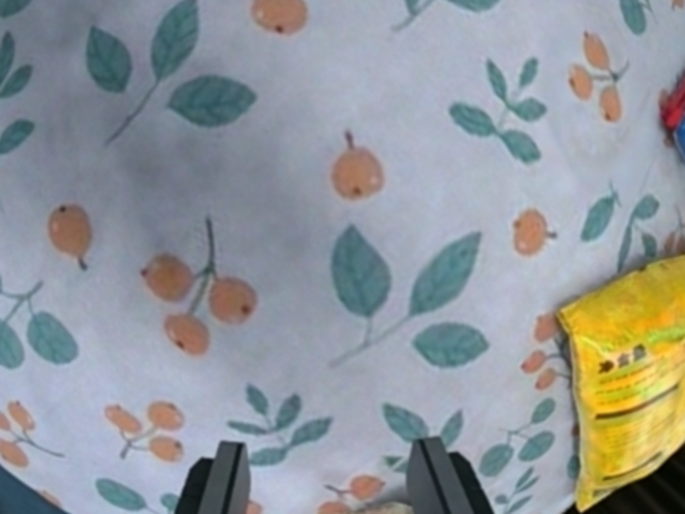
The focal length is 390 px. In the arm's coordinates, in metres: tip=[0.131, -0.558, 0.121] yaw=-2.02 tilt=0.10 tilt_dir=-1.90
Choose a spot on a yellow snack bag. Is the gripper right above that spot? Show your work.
Yellow snack bag: at (645, 361)
Going straight down, the gripper lands at: (302, 335)
Gap right in the image ≈ 0.188 m
Gap up in the image ≈ -0.024 m
Image right, in the arm's axes = (cos(yaw), sin(yaw)) = (cos(-2.02), sin(-2.02)) = (-0.434, -0.901)
Image up, in the arm's axes = (-sin(yaw), cos(yaw)) = (0.901, -0.434)
Move = gap right × image right + gap up × image up = 0.188 × (-0.434, -0.901) + (-0.024) × (0.901, -0.434) = (-0.103, -0.159) m
Target = tip + move = (0.131, -0.558) + (-0.103, -0.159) = (0.028, -0.717) m
Distance to move = √((-0.103)² + (-0.159)²) = 0.189 m
Lined up (within 0.02 m)? 0.189 ≥ 0.02, so no
